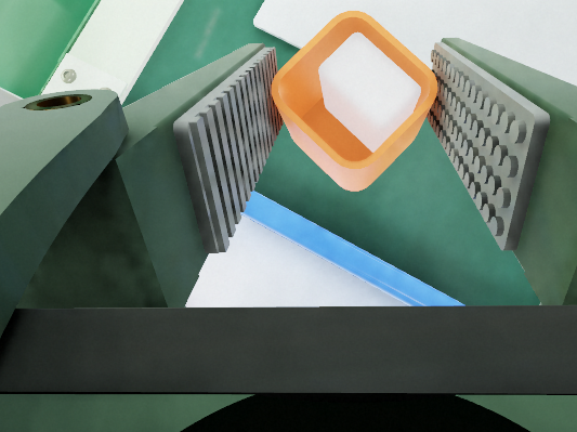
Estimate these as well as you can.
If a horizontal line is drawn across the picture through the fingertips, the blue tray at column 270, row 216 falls below it.
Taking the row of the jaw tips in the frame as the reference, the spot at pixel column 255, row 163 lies below it.
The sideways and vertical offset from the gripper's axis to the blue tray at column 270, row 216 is 3 centimetres left and 6 centimetres down.
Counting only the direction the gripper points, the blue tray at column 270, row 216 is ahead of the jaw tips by 3 centimetres.
